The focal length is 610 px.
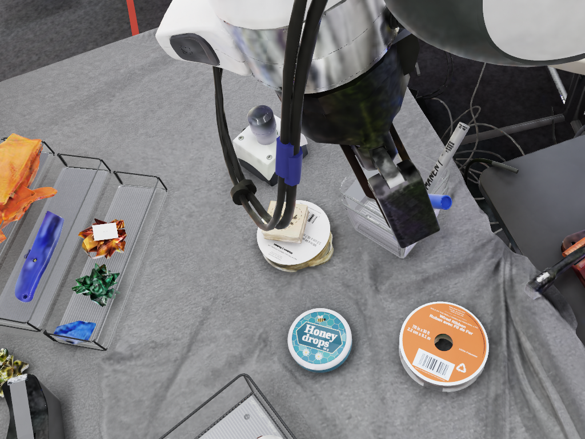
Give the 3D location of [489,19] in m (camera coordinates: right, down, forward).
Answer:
(0.053, -0.054, 0.164)

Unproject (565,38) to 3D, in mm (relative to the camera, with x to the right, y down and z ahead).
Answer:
(76, -50, 170)

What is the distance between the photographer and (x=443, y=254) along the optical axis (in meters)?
0.78

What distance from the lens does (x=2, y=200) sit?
0.79 metres

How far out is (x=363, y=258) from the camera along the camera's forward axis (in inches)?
31.48

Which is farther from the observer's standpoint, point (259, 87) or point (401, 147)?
point (259, 87)

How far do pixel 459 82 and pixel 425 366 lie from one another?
4.441 ft

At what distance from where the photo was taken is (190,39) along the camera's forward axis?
0.32 meters

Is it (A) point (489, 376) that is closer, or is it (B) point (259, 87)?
(A) point (489, 376)

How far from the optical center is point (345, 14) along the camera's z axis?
0.873 feet

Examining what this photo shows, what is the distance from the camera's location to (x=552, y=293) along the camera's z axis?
0.72 meters

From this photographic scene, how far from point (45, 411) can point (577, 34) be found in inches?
28.20

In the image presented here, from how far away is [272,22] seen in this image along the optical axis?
263 mm

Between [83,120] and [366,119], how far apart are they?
31.29 inches

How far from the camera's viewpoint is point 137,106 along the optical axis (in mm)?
1015

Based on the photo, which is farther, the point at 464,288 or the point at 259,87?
the point at 259,87

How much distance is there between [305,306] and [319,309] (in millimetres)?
32
